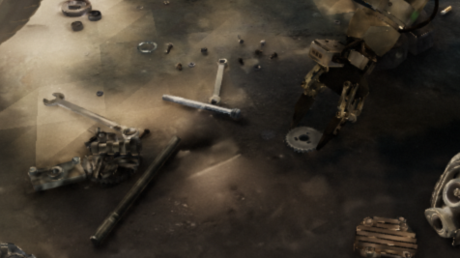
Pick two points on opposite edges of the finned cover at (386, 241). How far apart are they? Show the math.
True size ≈ 8.6 cm
Endpoints: (354, 241), (416, 241)
Size in the image = 416 − 354 = 62 px
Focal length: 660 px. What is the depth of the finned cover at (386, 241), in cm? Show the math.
Distance = focal length × true size ÷ size in the image = 660 × 8.6 ÷ 62 = 91.5 cm
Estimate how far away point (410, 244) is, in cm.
92.3
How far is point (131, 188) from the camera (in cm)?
102.6
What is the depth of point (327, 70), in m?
1.015
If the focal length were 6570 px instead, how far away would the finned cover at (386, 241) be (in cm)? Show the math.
Distance = focal length × true size ÷ size in the image = 6570 × 8.6 ÷ 62 = 911.3 cm
